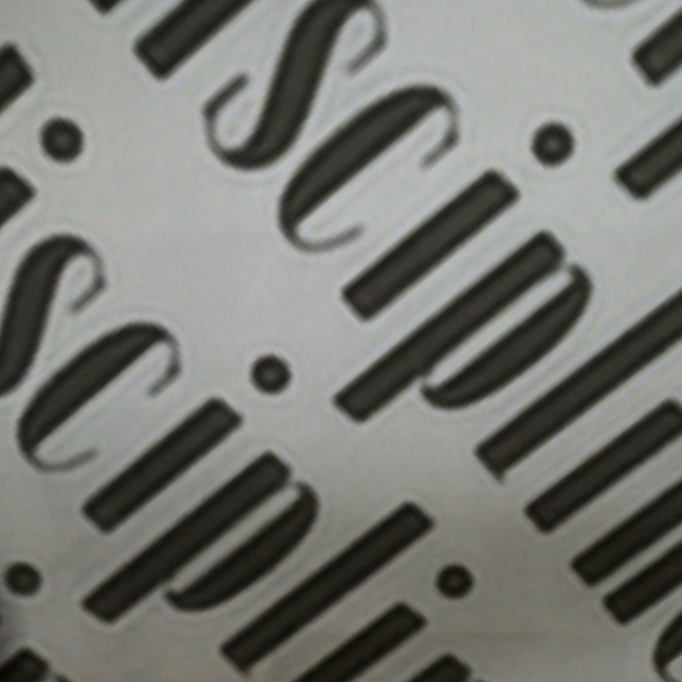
From the lens, the spot at (272,468) is about 0.099 m away.
In this image, the depth of the spot at (254,545) is roughly 0.101 m.
The spot at (646,441) has a depth from the camera of 0.099 m.
The real-world distance between the spot at (254,545) and the spot at (252,483) is approximately 0.008 m.
The camera is separated from the spot at (252,483) by 0.099 m.
